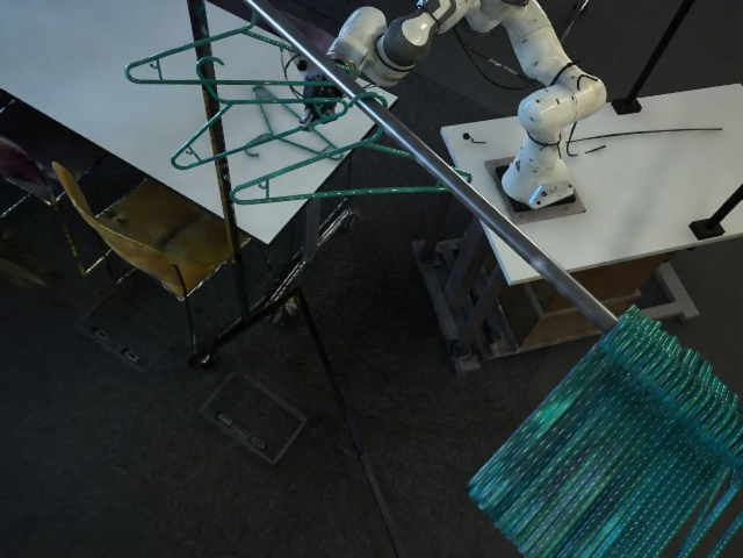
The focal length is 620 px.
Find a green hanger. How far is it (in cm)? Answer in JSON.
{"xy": [651, 514], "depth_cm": 75.3}
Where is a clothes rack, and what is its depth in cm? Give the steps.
Position in the image: (444, 170)
Edges: (360, 99), (613, 327)
Span in pixels = sqrt((613 - 360)^2 + (327 - 99)^2) = 341 px
True span: about 46.1 cm
Depth = focal length * true span / span in pixels = 620 * 46.1 / 341 = 83.8 cm
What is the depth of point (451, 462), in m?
2.254
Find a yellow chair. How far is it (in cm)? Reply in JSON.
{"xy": [167, 247], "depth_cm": 213.9}
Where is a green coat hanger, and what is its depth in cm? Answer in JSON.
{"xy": [309, 100], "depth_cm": 126.9}
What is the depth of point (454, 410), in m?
2.356
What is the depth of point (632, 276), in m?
2.090
